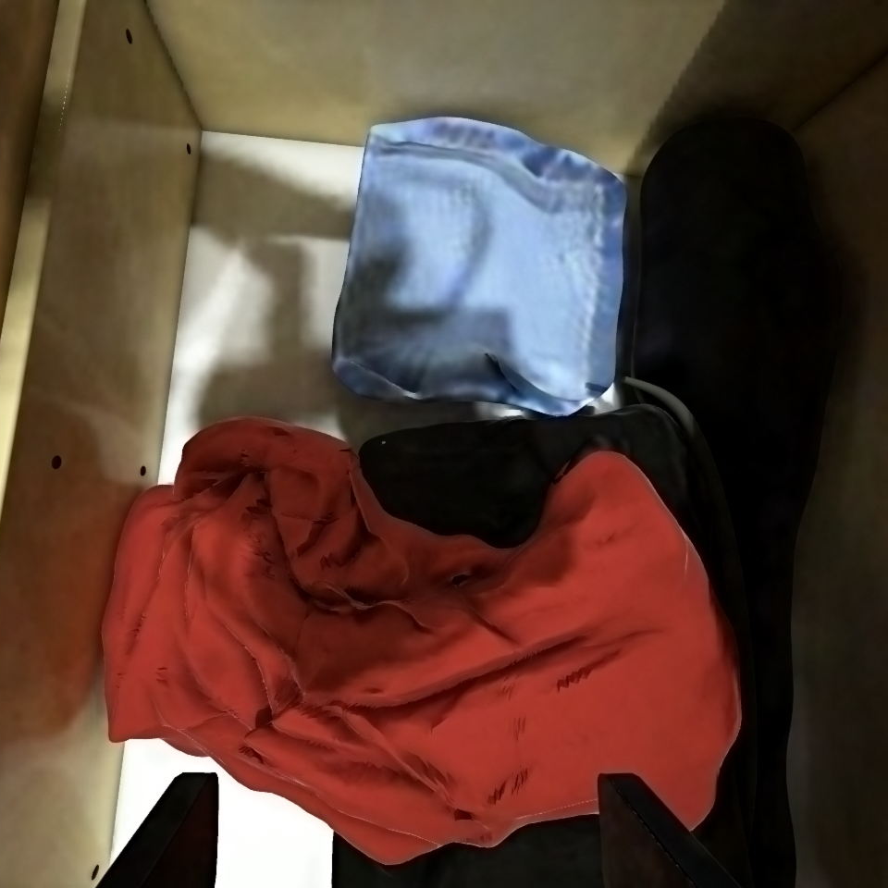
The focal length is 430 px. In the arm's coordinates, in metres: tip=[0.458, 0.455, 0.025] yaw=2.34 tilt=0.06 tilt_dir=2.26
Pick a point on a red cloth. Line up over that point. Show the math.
Red cloth: pixel (306, 674)
Going straight down, the gripper lands at: (379, 626)
Offset right in the image ≈ -0.034 m
Offset up in the image ≈ -0.023 m
Image right, in the arm's axes = (cos(yaw), sin(yaw)) = (cos(2.34), sin(2.34)) = (-0.696, 0.718)
Image up, in the arm's axes = (-sin(yaw), cos(yaw)) = (-0.718, -0.696)
Move = offset right × image right + offset up × image up = -0.034 × (-0.696, 0.718) + (-0.023) × (-0.718, -0.696) = (0.040, -0.008) m
Goal = tip + move = (0.458, 0.455) + (0.040, -0.008) = (0.498, 0.447) m
Distance to move = √(0.040² + (-0.008)²) = 0.041 m
Lined up before the move (within 0.02 m)? 0.041 ≥ 0.02, so no
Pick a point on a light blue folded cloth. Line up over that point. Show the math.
Light blue folded cloth: pixel (512, 284)
Going straight down, the gripper lands at: (379, 626)
Offset right in the image ≈ 0.097 m
Offset up in the image ≈ 0.208 m
Image right, in the arm's axes = (cos(yaw), sin(yaw)) = (cos(2.34), sin(2.34)) = (-0.696, 0.718)
Image up, in the arm's axes = (-sin(yaw), cos(yaw)) = (-0.718, -0.696)
Move = offset right × image right + offset up × image up = 0.097 × (-0.696, 0.718) + 0.208 × (-0.718, -0.696) = (-0.217, -0.075) m
Goal = tip + move = (0.458, 0.455) + (-0.217, -0.075) = (0.241, 0.380) m
Distance to move = √((-0.217)² + (-0.075)²) = 0.230 m
Lined up before the move (within 0.02 m)? 0.230 ≥ 0.02, so no
